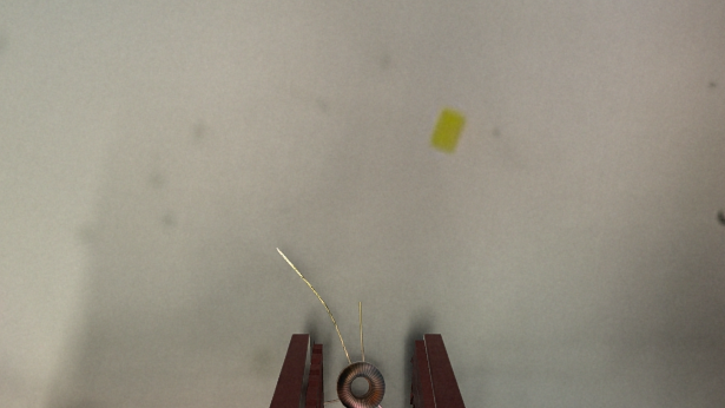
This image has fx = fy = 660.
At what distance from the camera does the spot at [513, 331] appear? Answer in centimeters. 18.0
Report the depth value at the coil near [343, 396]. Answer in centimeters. 16.4
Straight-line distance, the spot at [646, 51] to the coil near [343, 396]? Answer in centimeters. 13.1
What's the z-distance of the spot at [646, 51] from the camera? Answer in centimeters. 19.3
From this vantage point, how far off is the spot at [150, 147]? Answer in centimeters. 18.7
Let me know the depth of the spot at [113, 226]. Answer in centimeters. 18.3
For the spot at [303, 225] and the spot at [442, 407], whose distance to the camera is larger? spot at [303, 225]
